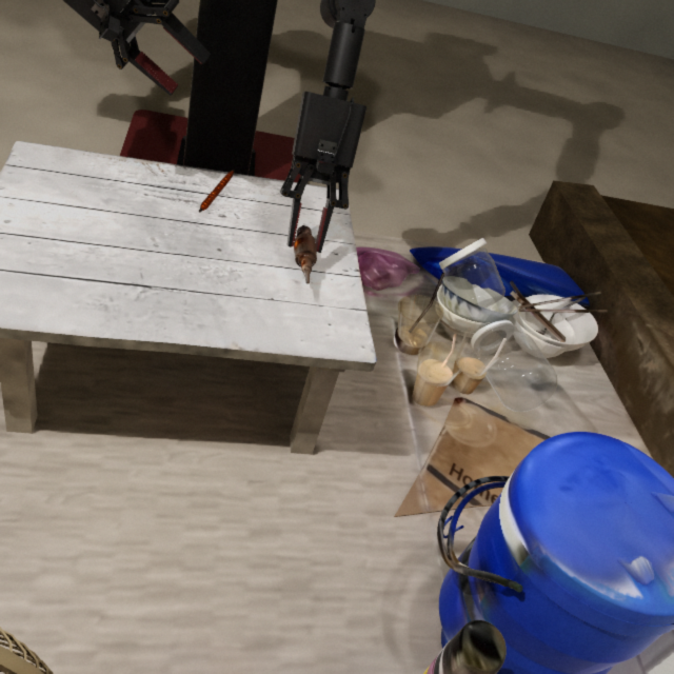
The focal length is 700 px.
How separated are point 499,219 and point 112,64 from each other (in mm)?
1273

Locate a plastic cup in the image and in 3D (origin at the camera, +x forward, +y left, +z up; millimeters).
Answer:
[431,360], at (1363, -183, -46)

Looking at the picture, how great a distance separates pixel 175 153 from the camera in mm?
1792

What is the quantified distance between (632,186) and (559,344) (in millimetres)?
1175

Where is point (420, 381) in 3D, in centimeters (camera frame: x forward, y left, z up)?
(133.0, -15.9, -8.5)

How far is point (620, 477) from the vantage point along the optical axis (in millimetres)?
813

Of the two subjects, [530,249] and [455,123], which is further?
[455,123]

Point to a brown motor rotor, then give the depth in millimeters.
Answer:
(306, 253), 1074 millimeters

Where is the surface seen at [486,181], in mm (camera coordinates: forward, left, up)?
(2171, -461, 480)

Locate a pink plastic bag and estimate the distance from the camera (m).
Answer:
(377, 266), 1.600 m

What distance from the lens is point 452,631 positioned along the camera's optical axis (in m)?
0.920

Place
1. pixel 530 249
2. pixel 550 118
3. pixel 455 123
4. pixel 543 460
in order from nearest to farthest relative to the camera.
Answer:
pixel 543 460 → pixel 530 249 → pixel 455 123 → pixel 550 118

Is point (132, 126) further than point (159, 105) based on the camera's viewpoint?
No

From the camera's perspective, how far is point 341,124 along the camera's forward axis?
105.3cm

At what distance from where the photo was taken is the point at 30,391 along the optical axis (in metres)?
1.074

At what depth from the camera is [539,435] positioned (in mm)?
1391

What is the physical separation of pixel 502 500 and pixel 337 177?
546 mm

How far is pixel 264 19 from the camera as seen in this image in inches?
58.27

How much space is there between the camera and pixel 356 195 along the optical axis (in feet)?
6.326

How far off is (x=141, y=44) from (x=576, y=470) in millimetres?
2096
